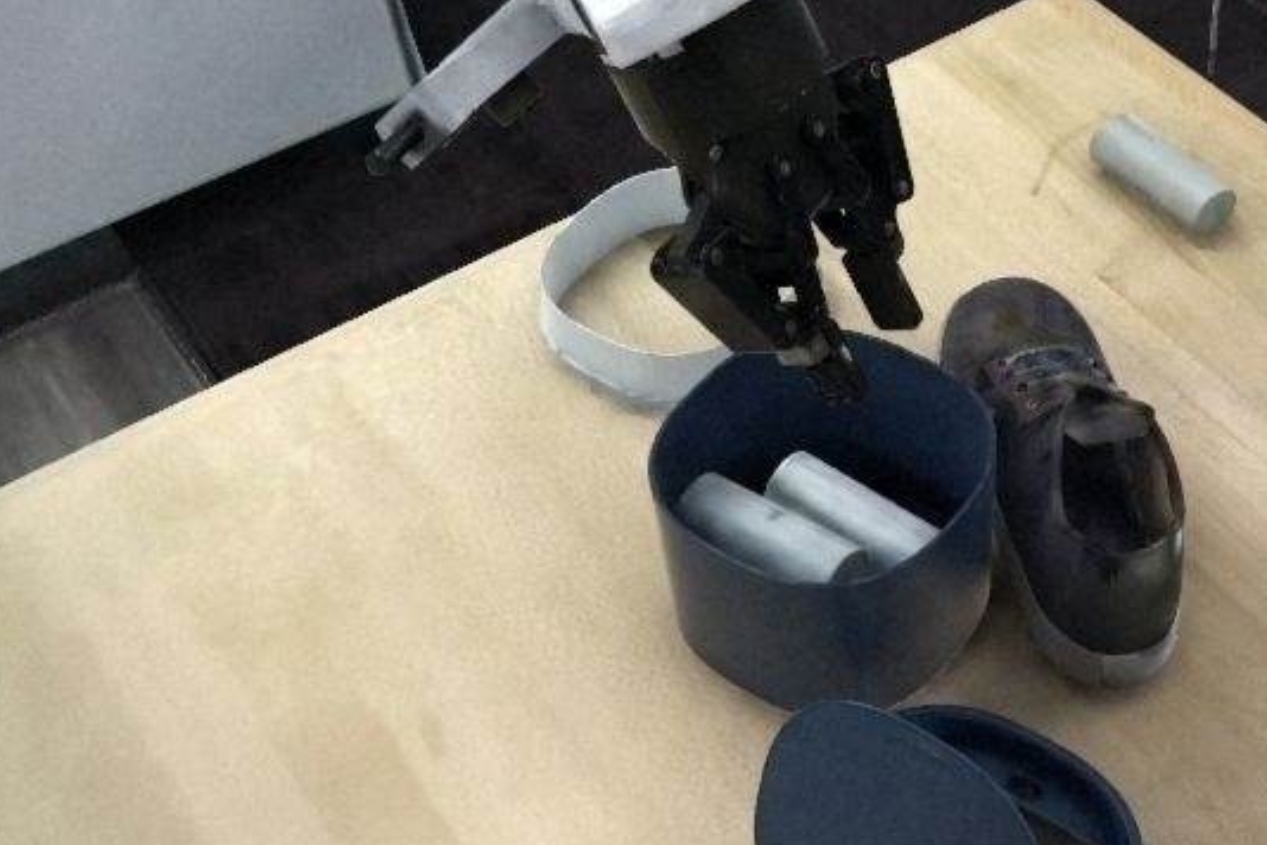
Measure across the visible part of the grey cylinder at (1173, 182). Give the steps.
True size ~ 8.5 cm
Opposite edges: (1098, 127), (1226, 222)
Apparent size = sqrt((1226 - 1098)**2 + (222 - 127)**2) = 159 px
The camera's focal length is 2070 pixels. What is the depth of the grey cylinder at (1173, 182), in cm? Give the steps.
Depth = focal length * true size / apparent size = 2070 * 8.5 / 159 = 110.7 cm
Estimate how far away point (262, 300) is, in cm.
236.4
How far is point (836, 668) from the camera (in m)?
0.844
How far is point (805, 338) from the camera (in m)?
0.779
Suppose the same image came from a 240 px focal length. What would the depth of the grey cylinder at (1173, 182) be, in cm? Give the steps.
Depth = focal length * true size / apparent size = 240 * 8.5 / 159 = 12.8 cm
